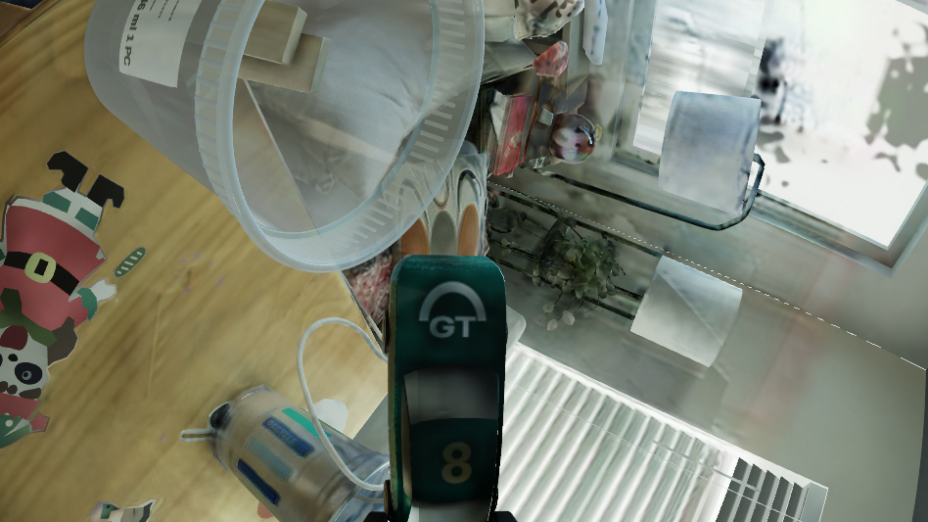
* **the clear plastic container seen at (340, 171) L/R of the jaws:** left
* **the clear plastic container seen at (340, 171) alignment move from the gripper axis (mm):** left by 39, up by 35
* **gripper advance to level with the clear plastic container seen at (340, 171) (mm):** 129
